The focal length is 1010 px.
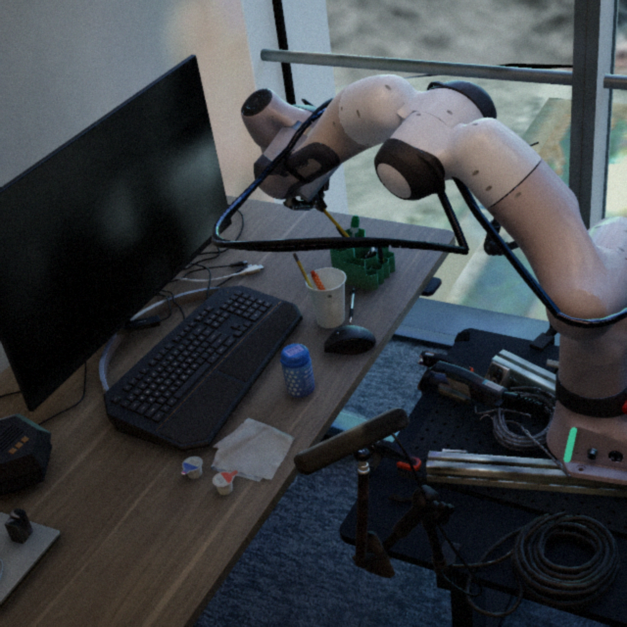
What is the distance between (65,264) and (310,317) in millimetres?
557

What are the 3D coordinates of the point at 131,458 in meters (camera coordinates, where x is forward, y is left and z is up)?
(1.904, 0.344, -0.275)

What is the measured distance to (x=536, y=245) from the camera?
1.47 meters

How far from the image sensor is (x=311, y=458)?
1342 mm

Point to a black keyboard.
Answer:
[198,391]

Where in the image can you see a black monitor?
[152,204]

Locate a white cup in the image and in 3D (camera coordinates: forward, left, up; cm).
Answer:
(333,309), at (212.5, -4.2, 0.9)

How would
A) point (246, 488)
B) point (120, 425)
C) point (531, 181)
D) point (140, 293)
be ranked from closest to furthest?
point (531, 181) < point (246, 488) < point (120, 425) < point (140, 293)

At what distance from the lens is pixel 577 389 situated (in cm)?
159.3

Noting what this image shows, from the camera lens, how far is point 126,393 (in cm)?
198.5

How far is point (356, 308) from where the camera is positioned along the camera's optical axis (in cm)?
220.9

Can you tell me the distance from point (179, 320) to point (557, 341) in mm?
1422

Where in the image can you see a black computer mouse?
[352,336]

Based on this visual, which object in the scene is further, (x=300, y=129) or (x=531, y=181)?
(x=300, y=129)

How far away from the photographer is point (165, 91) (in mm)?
2076

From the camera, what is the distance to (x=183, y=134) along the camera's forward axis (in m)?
2.16

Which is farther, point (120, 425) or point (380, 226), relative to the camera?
point (380, 226)

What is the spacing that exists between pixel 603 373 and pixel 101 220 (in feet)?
3.28

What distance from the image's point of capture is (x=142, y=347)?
2.19m

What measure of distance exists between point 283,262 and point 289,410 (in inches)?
21.18

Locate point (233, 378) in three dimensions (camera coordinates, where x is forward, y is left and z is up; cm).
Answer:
(202.0, 16.0, -13.1)
